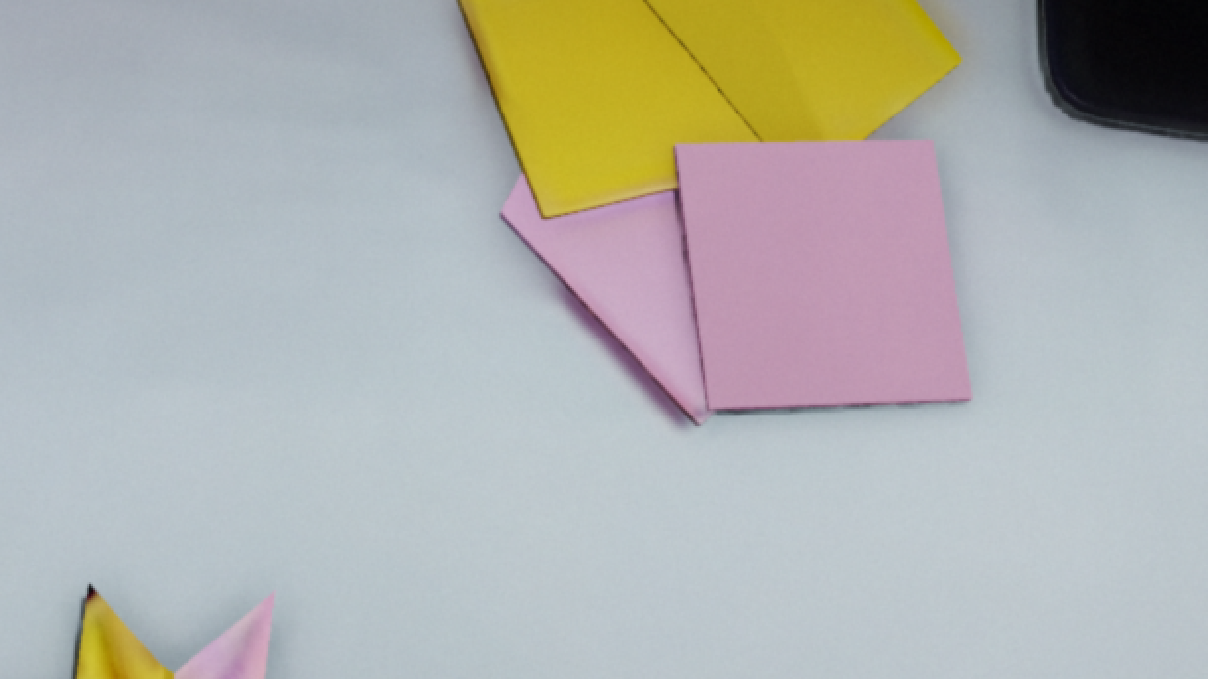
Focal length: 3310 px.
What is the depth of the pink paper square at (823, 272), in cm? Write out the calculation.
True span ≈ 7.2 cm
Opposite edges: (807, 142), (840, 404)
Span in the image = √((840 - 807)² + (404 - 142)²) = 264 px
Distance from the camera = focal length · true span / span in the image = 3310 · 7.2 / 264 = 90.3 cm
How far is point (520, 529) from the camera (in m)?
0.828
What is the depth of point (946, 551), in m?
0.846
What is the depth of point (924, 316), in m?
0.866
